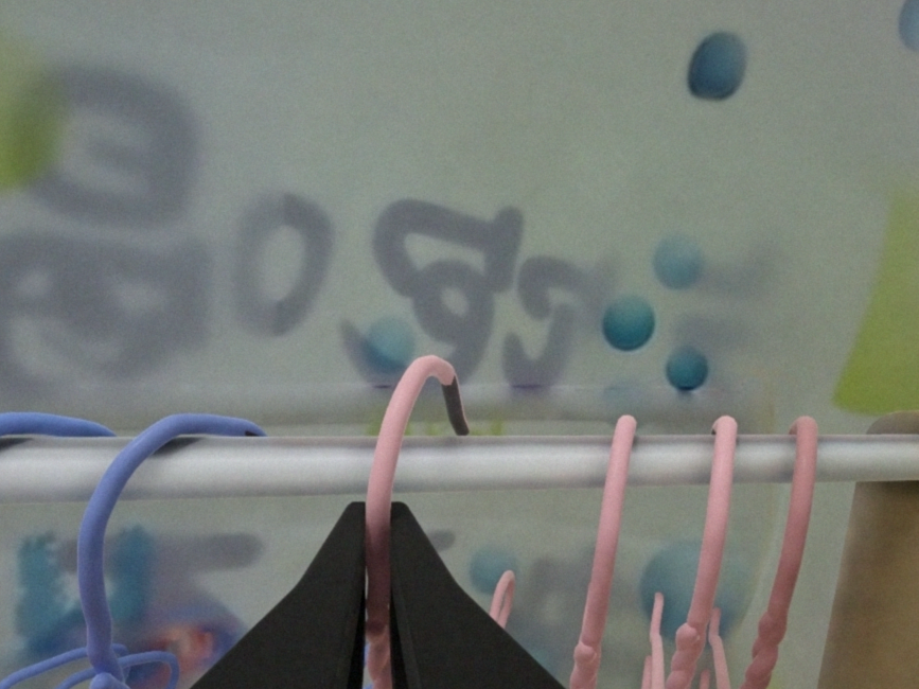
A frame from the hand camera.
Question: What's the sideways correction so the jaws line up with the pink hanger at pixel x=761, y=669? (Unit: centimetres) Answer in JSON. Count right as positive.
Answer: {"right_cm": 9.7}

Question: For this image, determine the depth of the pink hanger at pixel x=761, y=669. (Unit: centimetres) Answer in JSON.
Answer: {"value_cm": 14.7}

